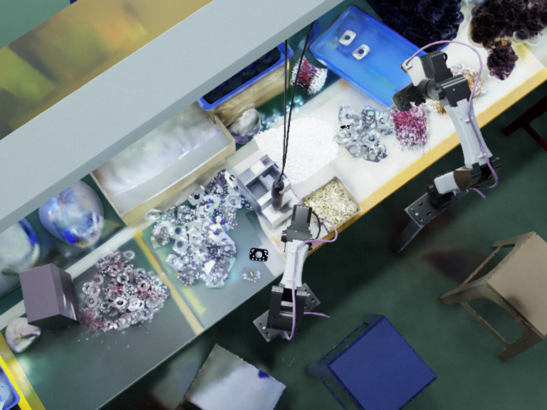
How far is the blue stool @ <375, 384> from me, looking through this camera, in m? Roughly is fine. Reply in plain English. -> Depth: 2.4 m.
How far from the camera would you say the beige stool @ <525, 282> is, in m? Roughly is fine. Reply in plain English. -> It's 2.5 m away.
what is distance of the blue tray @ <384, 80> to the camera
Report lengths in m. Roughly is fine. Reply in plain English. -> I'd estimate 2.4 m.
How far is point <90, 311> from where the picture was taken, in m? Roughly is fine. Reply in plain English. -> 2.2 m.
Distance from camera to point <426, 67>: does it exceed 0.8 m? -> Yes.
